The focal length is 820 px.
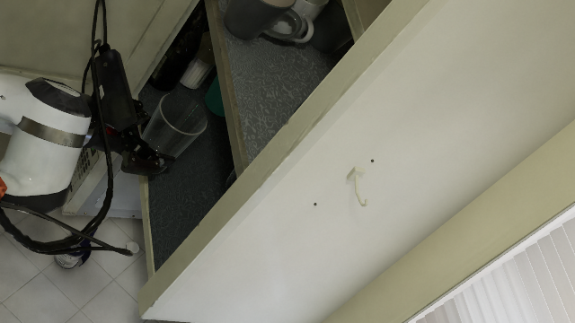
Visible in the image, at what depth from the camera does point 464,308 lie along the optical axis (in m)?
1.186

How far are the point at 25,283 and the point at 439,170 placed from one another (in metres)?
0.910

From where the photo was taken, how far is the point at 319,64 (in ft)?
4.606

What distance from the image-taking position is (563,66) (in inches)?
38.26

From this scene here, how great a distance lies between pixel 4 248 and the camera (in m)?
1.636

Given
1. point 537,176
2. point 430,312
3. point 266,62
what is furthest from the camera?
point 266,62

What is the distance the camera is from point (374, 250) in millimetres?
1265

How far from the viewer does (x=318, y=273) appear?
1292mm

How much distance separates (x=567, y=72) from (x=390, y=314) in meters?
0.503

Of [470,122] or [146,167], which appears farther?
[146,167]

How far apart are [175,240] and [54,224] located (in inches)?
17.39

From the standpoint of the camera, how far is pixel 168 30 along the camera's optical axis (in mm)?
1386

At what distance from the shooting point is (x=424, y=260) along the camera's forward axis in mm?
1258

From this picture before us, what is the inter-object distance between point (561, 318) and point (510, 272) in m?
0.102

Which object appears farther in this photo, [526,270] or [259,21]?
[259,21]

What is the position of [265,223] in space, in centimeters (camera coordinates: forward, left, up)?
(113.7, 3.0, -8.6)

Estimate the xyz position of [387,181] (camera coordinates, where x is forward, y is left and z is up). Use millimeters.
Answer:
(1108, -135, -27)

